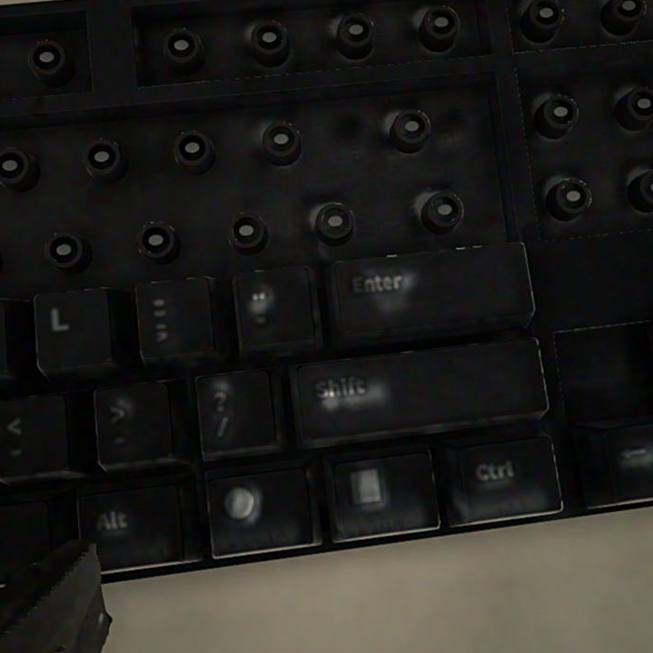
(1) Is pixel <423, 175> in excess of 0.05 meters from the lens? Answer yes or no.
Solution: Yes
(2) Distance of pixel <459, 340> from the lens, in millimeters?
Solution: 126 millimeters
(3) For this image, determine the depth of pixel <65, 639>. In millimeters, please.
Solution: 75 millimeters
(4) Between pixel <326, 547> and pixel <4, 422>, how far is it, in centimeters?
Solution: 6.7 centimeters
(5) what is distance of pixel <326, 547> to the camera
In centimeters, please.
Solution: 11.7 centimeters
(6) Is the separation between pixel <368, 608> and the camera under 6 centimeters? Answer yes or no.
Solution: No
